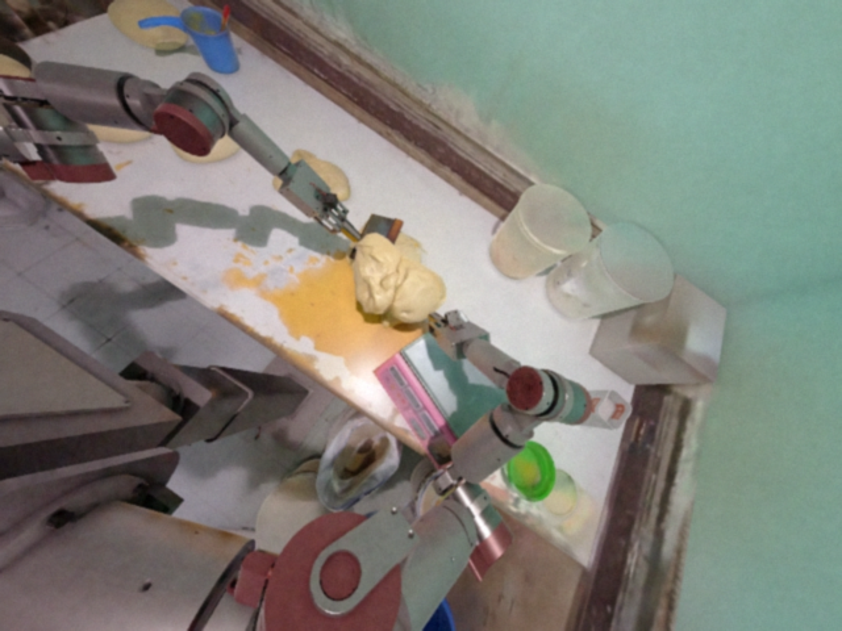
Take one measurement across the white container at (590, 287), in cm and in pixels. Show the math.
True size ≈ 24.6 cm
Opposite edges: (598, 235), (616, 309)
Size in the image = √((616 − 598)² + (309 − 235)²) = 76 px
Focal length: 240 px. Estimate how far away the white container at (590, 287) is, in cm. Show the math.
Distance from the camera = focal length × true size / size in the image = 240 × 24.6 / 76 = 77.7 cm
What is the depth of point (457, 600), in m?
1.03
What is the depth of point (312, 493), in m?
1.04
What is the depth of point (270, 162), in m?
0.47
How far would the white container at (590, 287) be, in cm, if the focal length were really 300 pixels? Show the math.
Distance from the camera = focal length × true size / size in the image = 300 × 24.6 / 76 = 97.1 cm
